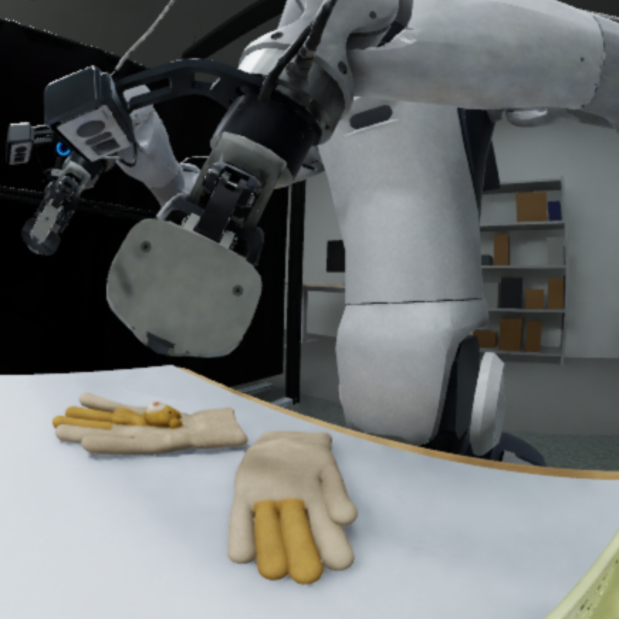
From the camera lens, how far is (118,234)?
1.22 m

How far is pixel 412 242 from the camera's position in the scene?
0.44m

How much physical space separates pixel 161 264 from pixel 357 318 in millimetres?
377

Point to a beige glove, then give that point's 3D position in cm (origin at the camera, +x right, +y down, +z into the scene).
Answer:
(112, 430), at (-18.9, 12.4, 29.1)

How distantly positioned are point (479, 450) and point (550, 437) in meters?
1.40

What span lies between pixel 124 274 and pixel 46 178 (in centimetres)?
127.6

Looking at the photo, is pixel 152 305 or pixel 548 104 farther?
pixel 548 104

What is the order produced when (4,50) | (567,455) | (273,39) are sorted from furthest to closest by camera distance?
(567,455) → (4,50) → (273,39)

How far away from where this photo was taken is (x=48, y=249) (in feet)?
1.26

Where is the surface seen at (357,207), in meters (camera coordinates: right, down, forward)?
(0.069, -0.148, 0.490)

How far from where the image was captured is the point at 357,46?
179mm

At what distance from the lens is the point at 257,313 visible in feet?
6.18

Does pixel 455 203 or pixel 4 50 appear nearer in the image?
pixel 455 203

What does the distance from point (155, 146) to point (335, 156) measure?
0.31m

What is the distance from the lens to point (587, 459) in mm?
1109

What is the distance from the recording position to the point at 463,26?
13.9 cm

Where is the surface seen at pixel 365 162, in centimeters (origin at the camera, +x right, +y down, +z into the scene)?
(8.0, -20.8, 45.9)

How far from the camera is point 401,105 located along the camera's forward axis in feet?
1.32
